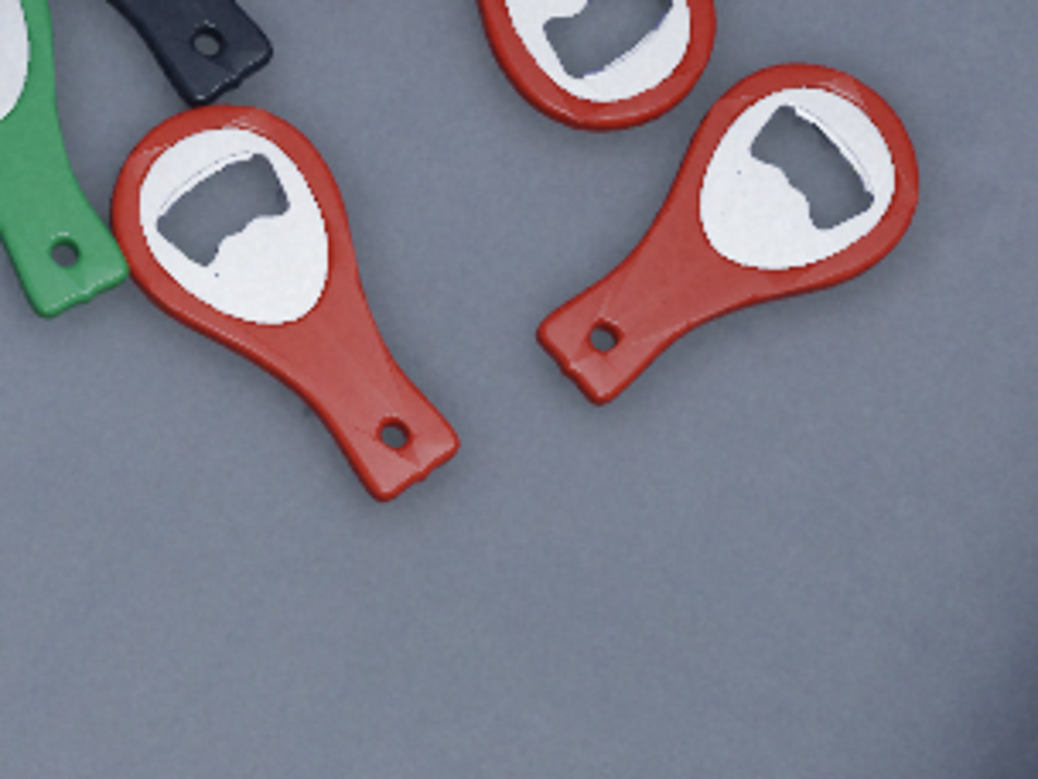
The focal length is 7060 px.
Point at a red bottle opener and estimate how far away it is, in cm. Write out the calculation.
Pixel: (752, 227)
Endpoints: (583, 396), (880, 99)
Size in pixels = √((880 - 583)² + (396 - 99)²) = 420 px
Real size ≈ 9.5 cm
Distance from the camera = focal length × real size / size in pixels = 7060 × 9.5 / 420 = 159.7 cm
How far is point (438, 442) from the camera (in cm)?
149.4
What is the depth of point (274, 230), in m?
1.50
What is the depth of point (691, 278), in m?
1.51
